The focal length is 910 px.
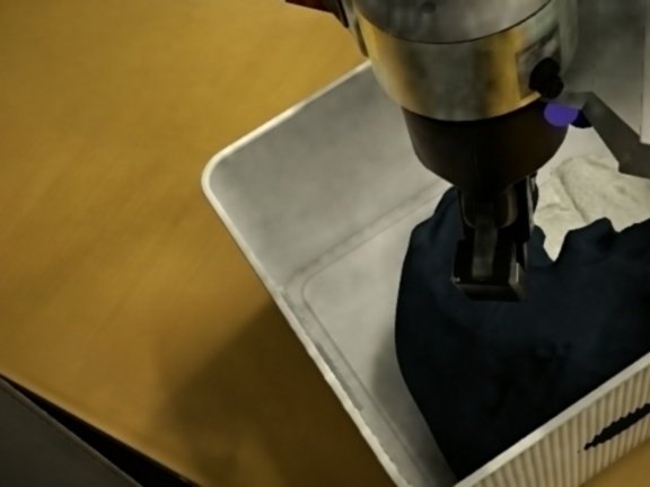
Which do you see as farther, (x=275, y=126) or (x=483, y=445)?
(x=275, y=126)

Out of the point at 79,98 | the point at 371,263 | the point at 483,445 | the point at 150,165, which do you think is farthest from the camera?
the point at 79,98

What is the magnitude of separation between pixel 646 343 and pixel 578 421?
0.07 m

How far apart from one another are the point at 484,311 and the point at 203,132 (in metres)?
0.40

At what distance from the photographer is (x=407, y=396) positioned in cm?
66.7

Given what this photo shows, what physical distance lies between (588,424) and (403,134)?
0.926 ft

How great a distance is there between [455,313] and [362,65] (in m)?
0.19

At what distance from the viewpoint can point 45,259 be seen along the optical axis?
83.1 centimetres

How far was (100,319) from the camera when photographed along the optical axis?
0.78 m

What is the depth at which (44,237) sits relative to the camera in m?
0.85

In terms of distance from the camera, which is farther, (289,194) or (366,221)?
(366,221)

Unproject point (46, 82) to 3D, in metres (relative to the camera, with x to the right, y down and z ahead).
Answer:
(-0.293, -0.169, 0.963)

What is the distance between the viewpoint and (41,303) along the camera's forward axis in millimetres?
805

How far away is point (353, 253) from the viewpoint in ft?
2.45

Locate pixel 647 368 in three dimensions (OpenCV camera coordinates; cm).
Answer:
(17.4, 6.7, 49.1)

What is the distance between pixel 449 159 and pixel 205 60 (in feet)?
1.86

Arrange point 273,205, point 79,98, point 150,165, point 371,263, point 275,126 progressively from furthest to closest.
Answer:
point 79,98 → point 150,165 → point 371,263 → point 273,205 → point 275,126

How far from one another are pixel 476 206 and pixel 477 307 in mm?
152

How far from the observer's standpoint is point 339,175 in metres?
0.70

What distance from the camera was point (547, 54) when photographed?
348 mm

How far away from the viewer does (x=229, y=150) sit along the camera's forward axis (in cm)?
62.6

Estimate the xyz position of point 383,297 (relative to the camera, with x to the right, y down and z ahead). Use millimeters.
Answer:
(46, 42, 717)

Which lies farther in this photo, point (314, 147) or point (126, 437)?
point (126, 437)
